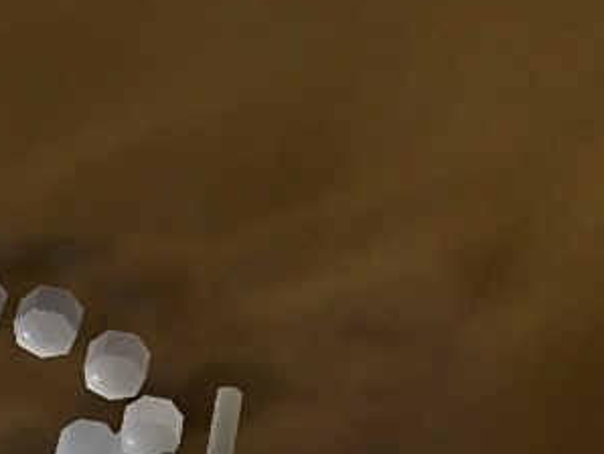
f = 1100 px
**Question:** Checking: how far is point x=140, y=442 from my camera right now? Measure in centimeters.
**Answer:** 7.1 centimeters

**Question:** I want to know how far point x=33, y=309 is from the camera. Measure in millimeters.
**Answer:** 66 millimeters

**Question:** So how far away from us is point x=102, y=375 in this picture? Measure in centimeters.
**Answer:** 6.8 centimeters

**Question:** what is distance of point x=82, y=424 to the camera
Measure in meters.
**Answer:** 0.074 meters

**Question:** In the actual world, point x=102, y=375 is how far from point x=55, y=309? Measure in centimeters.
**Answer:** 0.5 centimeters

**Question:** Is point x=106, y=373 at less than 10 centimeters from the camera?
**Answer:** yes

